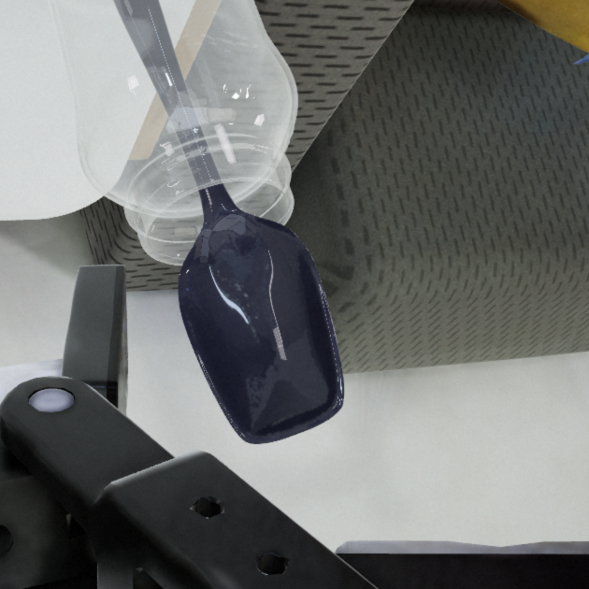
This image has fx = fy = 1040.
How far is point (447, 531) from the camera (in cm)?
87.5
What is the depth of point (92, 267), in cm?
15.6
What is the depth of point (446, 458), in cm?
91.6
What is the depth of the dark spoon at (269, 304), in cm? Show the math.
Actual span ≈ 5.3 cm
Opposite edges: (187, 332), (323, 287)
Span in pixels = √((323 - 187)² + (332 - 287)²) = 143 px
Depth = focal length × actual span / span in pixels = 1040 × 5.3 / 143 = 38.5 cm
